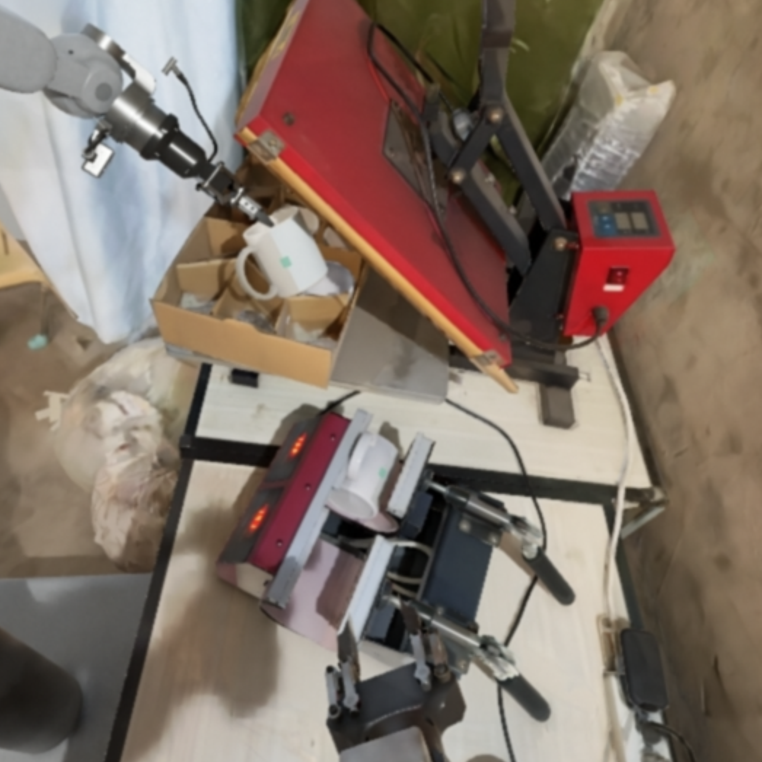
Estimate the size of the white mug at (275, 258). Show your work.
Actual span ≈ 11.7 cm
Edge pixels: (237, 278), (314, 239)
Span in pixels = √((314 − 237)² + (278 − 239)²) = 86 px
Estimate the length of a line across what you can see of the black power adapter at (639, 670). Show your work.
Actual span ≈ 5.1 cm
Edge pixels: (625, 673), (662, 666)
Span in pixels = √((662 − 625)² + (673 − 666)²) = 38 px
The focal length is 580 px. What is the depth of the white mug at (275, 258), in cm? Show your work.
Distance from the camera = focal length × actual span ÷ span in pixels = 580 × 11.7 ÷ 86 = 78.9 cm
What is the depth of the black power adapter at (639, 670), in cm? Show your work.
Distance from the camera = focal length × actual span ÷ span in pixels = 580 × 5.1 ÷ 38 = 77.8 cm
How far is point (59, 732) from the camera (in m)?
0.996
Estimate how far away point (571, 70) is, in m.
1.241
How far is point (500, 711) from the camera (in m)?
0.751
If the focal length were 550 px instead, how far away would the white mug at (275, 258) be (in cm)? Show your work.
Distance from the camera = focal length × actual span ÷ span in pixels = 550 × 11.7 ÷ 86 = 74.8 cm
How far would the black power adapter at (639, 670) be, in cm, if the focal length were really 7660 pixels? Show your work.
Distance from the camera = focal length × actual span ÷ span in pixels = 7660 × 5.1 ÷ 38 = 1028.1 cm
